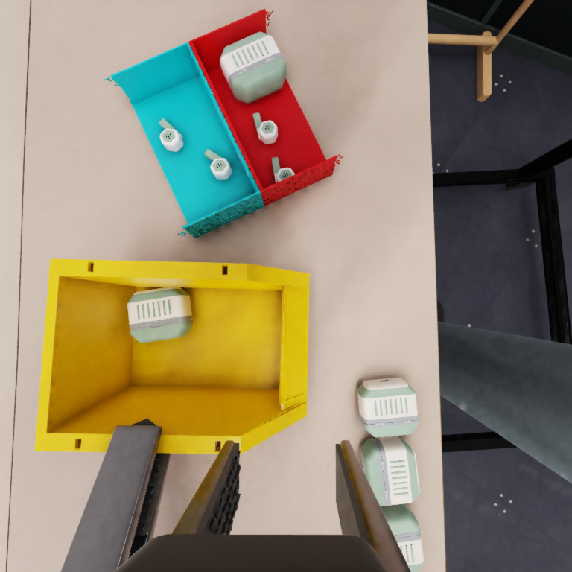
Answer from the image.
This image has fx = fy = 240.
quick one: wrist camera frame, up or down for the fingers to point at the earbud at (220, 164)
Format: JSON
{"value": "up"}
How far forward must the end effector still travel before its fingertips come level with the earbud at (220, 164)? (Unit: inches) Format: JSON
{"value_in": 4.0}
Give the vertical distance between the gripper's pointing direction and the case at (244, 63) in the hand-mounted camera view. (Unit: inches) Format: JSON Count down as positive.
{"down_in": -11.0}
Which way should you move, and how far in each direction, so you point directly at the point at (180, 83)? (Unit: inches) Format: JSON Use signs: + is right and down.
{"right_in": -4.2, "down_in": -11.0}
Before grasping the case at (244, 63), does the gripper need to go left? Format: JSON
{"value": true}
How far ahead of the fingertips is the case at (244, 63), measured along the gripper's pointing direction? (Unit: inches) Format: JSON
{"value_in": 3.6}
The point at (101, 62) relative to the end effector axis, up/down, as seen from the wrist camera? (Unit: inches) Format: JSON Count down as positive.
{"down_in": -11.9}
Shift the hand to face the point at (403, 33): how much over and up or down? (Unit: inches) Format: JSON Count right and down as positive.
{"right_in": 4.3, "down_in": -13.2}
